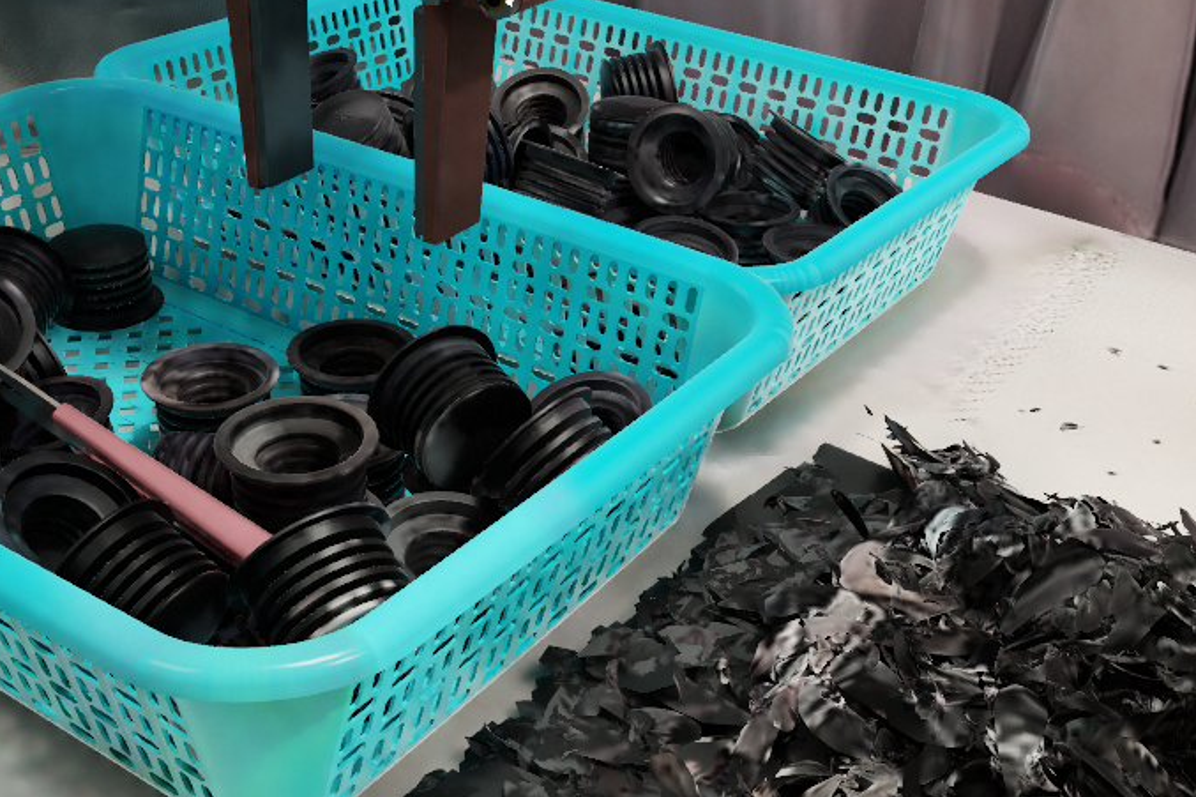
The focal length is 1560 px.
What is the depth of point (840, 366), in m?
0.520
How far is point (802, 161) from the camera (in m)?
0.569
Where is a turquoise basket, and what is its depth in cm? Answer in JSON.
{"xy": [960, 163], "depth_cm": 50.4}
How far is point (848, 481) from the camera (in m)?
0.454
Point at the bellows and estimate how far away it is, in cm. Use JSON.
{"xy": [795, 165], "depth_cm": 56.9}
